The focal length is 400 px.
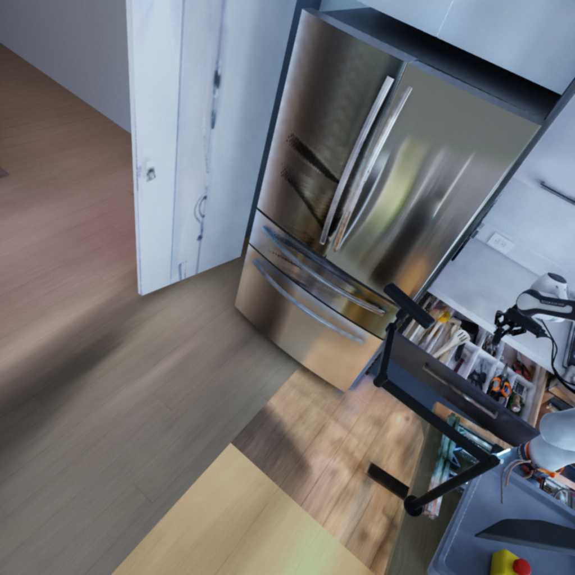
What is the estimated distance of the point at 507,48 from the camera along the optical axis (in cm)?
131.8

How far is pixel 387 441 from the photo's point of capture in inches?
91.07

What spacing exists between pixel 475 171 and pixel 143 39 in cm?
132.2

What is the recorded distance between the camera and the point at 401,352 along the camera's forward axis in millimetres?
1756

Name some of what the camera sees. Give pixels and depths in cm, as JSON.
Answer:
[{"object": "fridge door", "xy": [425, 214], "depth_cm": 151.3}, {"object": "open drawer", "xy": [428, 375], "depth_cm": 172.9}]

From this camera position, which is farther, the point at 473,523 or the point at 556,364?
the point at 556,364

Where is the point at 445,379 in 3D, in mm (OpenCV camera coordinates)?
(669, 390, 1684)

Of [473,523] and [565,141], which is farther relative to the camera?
[565,141]

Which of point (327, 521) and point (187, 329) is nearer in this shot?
point (327, 521)

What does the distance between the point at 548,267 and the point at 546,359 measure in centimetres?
63.1

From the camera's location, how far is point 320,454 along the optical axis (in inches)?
85.20

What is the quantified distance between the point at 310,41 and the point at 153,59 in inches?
25.15

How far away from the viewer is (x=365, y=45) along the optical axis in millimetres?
1333

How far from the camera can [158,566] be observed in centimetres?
167.7

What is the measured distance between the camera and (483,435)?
1.611 metres

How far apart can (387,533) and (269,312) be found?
1.307 m

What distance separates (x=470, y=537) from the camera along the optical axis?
3.723 ft

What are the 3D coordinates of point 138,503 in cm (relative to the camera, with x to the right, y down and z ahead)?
(-68.0, 98.8, 180.9)
